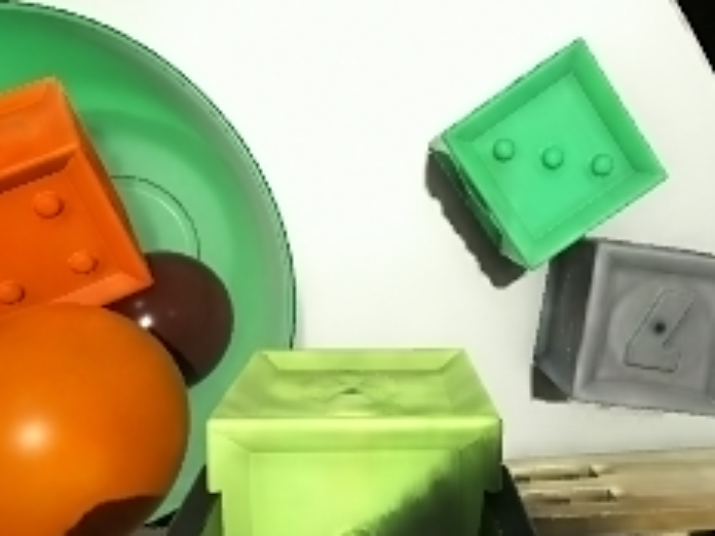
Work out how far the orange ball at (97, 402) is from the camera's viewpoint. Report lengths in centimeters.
About 17.1 centimeters.
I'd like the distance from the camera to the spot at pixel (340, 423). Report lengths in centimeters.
About 12.6 centimeters.
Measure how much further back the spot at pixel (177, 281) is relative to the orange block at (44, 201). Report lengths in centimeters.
About 3.4 centimeters.
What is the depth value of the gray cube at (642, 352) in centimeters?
About 23.3 centimeters.
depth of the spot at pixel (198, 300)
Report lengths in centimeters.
About 23.5 centimeters.
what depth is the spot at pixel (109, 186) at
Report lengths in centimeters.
About 25.6 centimeters.
